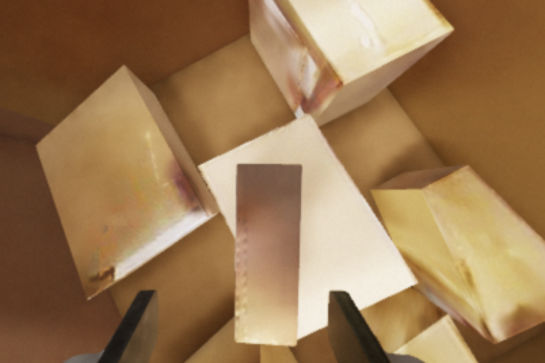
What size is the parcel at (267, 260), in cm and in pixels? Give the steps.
Physical size ≈ 12.9 cm
Endpoints: (267, 343), (269, 163)
Size in the image = sqrt((269 - 267)^2 + (343 - 163)^2) = 180 px
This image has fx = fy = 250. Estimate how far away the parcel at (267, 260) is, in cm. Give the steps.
Depth = focal length * physical size / size in the image = 250 * 12.9 / 180 = 17.9 cm
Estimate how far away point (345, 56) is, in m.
0.246
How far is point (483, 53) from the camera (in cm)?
26.8
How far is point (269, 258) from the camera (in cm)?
17.6
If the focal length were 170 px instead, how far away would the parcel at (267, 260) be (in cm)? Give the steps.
Depth = focal length * physical size / size in the image = 170 * 12.9 / 180 = 12.2 cm
